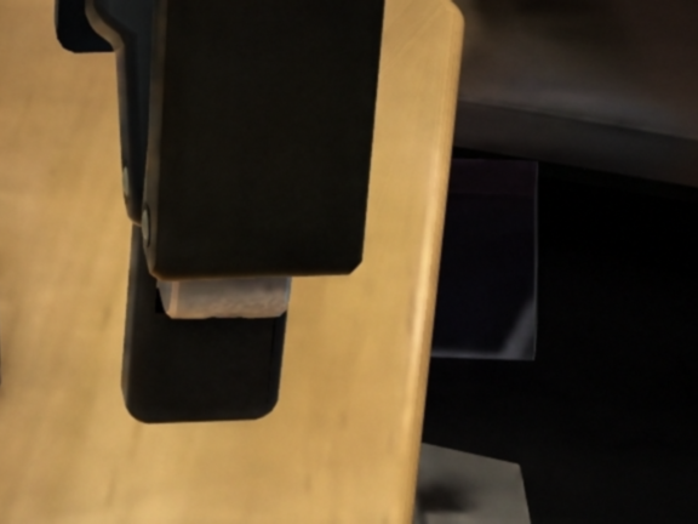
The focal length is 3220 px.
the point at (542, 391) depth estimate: 165.8 cm
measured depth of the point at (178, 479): 76.1 cm
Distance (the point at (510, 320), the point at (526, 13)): 13.2 cm
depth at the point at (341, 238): 40.5 cm
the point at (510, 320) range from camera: 128.8 cm
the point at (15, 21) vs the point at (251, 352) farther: the point at (15, 21)
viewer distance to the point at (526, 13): 132.8 cm
